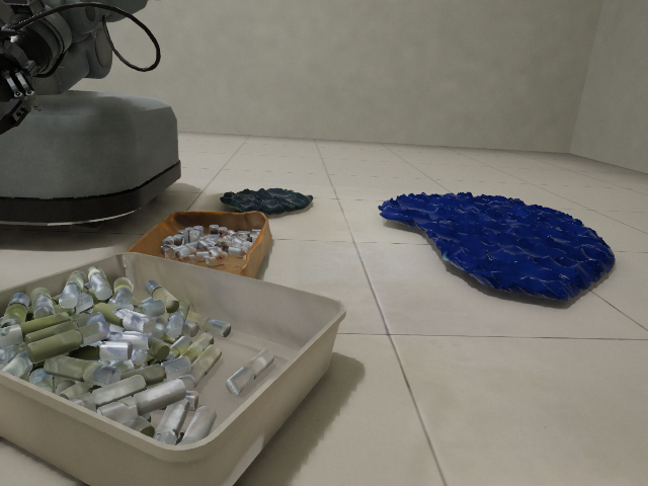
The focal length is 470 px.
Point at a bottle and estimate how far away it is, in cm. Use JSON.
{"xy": [73, 296], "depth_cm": 54.8}
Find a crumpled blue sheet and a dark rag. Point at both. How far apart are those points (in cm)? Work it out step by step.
Crumpled blue sheet: at (537, 244), depth ≈ 98.4 cm
Dark rag: at (286, 203), depth ≈ 123.2 cm
Offset in the image plane ≈ 55.6 cm
Depth offset = 123.2 - 98.4 = 24.8 cm
Straight-line distance = √(offset in the image plane² + depth offset²) = √(55.6² + 24.8²) = 60.9 cm
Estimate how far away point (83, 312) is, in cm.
64.0
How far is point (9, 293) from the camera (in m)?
0.549
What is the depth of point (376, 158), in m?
2.313
